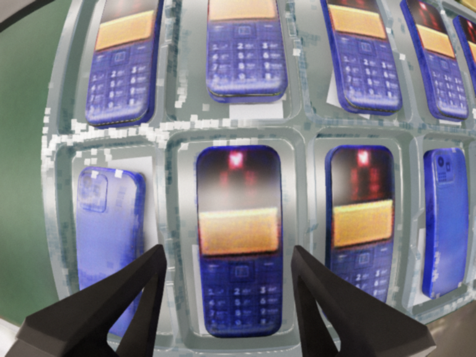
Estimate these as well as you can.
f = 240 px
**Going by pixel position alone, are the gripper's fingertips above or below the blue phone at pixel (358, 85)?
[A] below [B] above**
[A] below

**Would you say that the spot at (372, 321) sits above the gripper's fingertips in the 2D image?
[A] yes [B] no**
[B] no

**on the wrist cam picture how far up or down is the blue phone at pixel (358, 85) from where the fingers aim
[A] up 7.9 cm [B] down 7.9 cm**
[A] up 7.9 cm

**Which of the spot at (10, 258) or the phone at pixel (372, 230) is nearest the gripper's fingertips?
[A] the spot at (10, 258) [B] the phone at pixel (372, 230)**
[B] the phone at pixel (372, 230)

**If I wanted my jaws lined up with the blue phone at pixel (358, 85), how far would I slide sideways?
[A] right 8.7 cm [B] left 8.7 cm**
[A] right 8.7 cm

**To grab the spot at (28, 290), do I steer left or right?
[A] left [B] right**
[A] left

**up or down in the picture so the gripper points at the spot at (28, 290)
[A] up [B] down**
[B] down

